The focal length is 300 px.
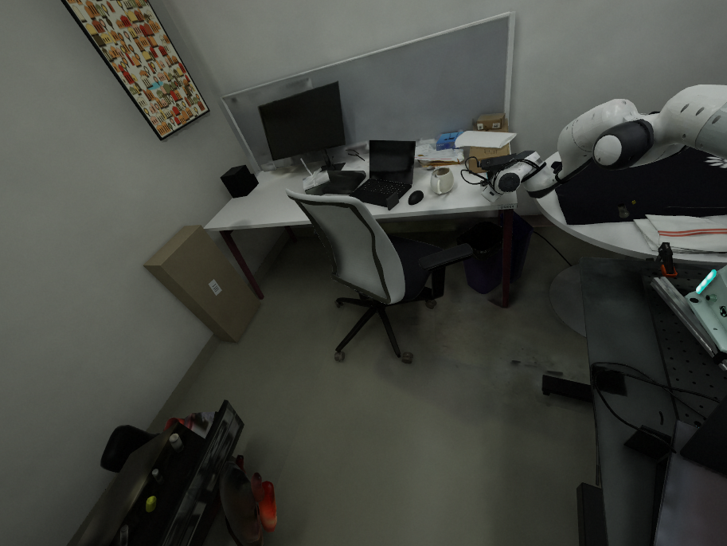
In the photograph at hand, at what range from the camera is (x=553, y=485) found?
3.882 feet

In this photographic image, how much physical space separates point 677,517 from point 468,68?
6.014ft

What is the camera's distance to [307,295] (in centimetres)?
230.1

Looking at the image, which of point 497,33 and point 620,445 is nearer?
point 620,445

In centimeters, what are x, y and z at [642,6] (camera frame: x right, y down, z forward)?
(121.2, -115.7, 130.3)

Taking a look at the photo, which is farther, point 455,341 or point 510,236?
point 455,341

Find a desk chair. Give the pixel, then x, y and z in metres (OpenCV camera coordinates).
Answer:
[353, 253], at (-0.051, -0.096, 1.396)

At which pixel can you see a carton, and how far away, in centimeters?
(193, 265), 179.8 centimeters

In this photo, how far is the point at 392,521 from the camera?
1.23m

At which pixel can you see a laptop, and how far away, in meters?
[388, 167], 1.646 meters

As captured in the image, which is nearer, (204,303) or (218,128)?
(204,303)

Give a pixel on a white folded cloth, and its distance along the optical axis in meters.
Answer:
[687, 232], 0.929 meters

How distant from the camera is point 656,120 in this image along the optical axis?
65.6 centimetres

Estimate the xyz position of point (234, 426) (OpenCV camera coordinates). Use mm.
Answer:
(-595, 700, 1359)

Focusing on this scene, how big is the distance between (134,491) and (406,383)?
119.4 centimetres

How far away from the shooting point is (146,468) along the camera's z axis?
1070mm

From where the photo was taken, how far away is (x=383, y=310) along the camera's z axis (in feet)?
5.90

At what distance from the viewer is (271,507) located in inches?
41.38

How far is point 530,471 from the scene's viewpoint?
1.23 meters

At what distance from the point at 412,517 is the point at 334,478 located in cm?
37.3

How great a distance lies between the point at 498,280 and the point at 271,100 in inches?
74.96
